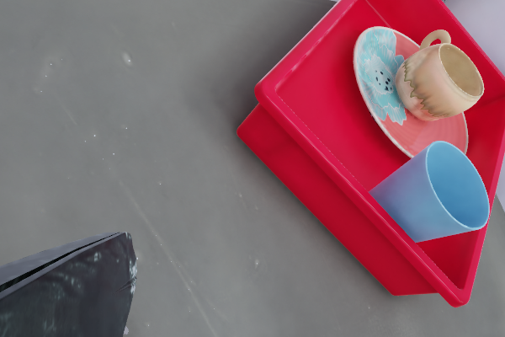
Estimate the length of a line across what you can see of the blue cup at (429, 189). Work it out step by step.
True size ≈ 8.1 cm
Endpoints: (408, 161), (462, 232)
Apparent size = sqrt((462 - 408)^2 + (232 - 161)^2) = 89 px
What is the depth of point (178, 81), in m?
0.537
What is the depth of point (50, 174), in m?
0.417
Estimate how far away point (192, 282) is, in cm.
45.0
